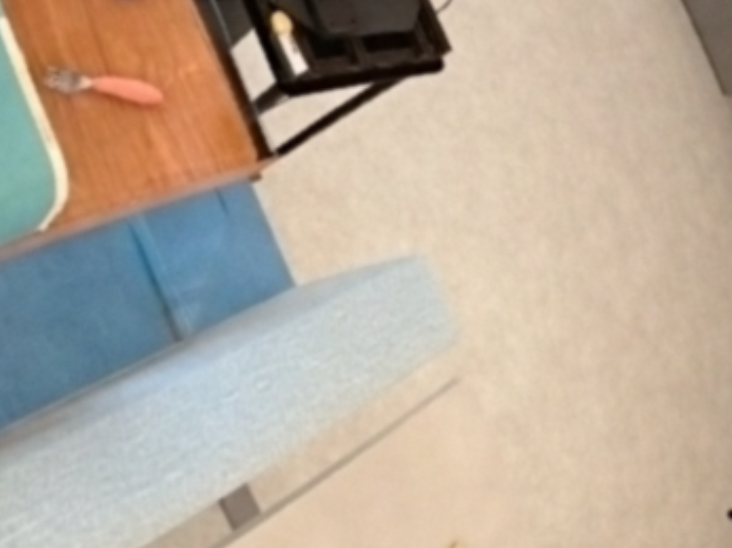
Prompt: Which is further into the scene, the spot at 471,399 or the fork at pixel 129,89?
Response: spot at 471,399

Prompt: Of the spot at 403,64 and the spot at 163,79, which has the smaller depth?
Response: spot at 163,79

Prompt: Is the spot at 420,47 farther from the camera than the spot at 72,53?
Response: Yes.

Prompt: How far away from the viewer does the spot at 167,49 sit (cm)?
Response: 74.1

